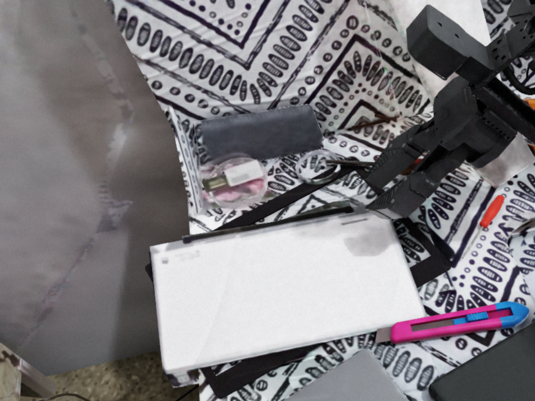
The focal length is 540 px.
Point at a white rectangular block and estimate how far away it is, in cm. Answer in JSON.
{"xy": [248, 172], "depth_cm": 77.3}
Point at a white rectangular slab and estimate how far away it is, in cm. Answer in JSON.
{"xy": [283, 295], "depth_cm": 66.2}
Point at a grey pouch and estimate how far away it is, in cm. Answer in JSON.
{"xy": [253, 131], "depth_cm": 77.2}
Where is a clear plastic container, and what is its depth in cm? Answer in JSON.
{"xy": [242, 203], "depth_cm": 74.5}
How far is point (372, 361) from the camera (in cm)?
59.5
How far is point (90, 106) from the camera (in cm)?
80.6
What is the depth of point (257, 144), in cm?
78.7
